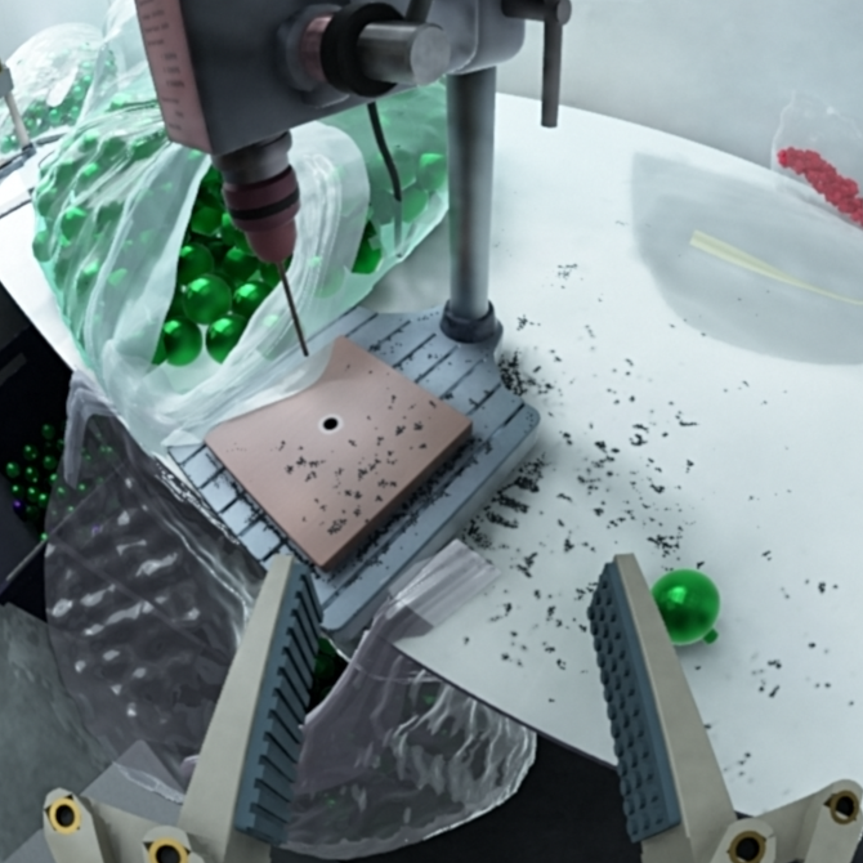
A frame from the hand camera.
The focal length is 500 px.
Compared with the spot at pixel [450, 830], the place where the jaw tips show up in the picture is higher.
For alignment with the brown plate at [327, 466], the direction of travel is left.
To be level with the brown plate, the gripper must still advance 125 millimetres.
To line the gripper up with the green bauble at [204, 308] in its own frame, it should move 173 millimetres to the left and 34 millimetres down.
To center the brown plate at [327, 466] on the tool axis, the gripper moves 63 millimetres to the left and 78 millimetres down.
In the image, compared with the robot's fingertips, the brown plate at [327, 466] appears higher.
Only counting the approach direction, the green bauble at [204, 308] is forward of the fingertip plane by 238 millimetres.
